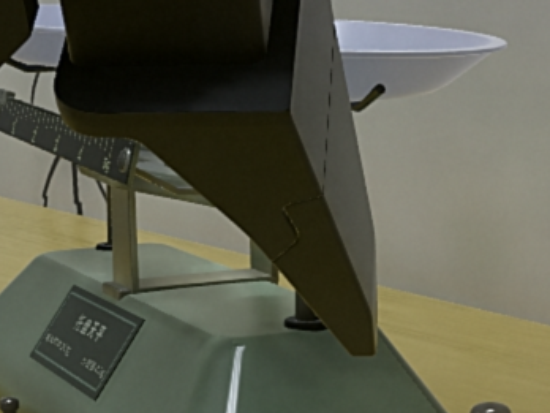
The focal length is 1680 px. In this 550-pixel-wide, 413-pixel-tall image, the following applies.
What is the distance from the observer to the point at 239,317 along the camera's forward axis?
1.196ft

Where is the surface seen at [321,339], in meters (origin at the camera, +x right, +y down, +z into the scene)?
(0.010, 0.028, 0.348)

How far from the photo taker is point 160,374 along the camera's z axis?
1.167 ft

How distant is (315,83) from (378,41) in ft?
0.525

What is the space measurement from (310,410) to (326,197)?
0.416 ft

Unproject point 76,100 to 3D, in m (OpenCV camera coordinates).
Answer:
(-0.023, -0.013, 0.200)

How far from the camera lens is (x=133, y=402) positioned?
359 millimetres

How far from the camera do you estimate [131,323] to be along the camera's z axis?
382mm

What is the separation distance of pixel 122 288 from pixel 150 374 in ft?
0.140

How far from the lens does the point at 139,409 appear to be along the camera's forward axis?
0.354m

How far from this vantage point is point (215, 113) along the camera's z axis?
0.644ft

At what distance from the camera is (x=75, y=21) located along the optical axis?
0.200m

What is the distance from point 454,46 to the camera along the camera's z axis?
0.359 metres

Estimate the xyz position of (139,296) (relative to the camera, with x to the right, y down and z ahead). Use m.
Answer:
(-0.032, 0.021, 0.394)

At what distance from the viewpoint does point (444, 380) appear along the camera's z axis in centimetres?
45.2
